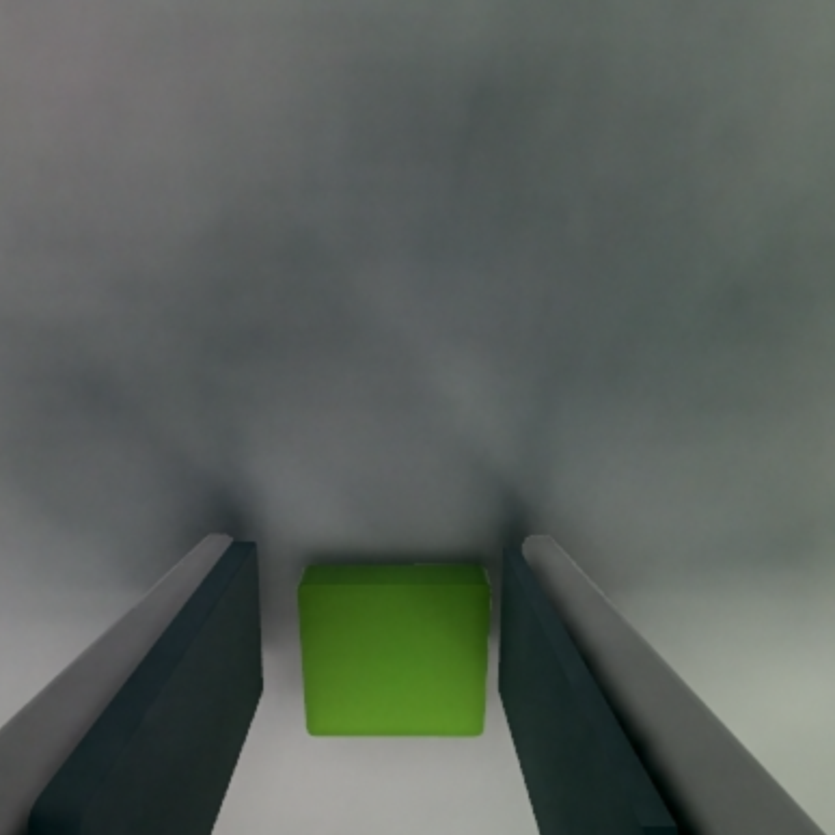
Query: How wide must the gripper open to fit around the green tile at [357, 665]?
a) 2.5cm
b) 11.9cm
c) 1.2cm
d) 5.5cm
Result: a) 2.5cm
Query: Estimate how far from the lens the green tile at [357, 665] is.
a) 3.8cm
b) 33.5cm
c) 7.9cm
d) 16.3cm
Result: c) 7.9cm
